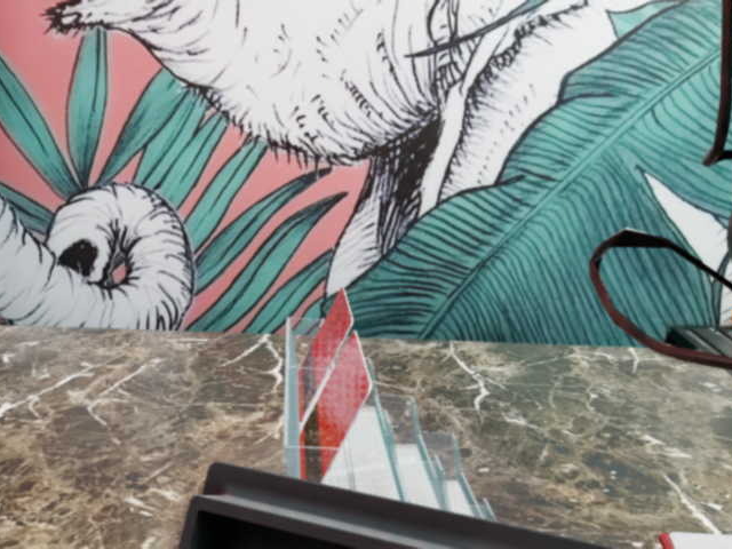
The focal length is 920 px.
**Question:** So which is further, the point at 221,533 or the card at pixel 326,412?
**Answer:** the card at pixel 326,412

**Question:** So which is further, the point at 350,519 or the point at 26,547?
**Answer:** the point at 26,547

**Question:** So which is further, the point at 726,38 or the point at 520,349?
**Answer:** the point at 520,349

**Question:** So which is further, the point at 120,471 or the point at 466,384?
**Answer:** the point at 466,384

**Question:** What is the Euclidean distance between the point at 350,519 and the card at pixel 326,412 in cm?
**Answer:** 16.5 centimeters

